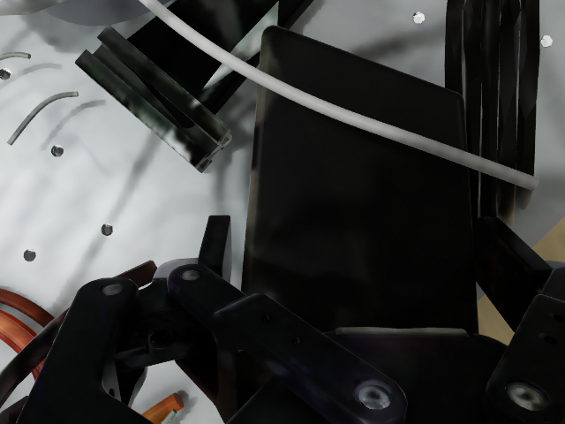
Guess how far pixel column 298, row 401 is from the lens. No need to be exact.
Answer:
About 3 inches.
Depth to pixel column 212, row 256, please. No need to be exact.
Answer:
That's 5 inches.
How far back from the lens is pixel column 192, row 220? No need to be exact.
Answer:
Approximately 8 inches.
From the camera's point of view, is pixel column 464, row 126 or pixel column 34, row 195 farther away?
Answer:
Pixel column 34, row 195 is more distant.
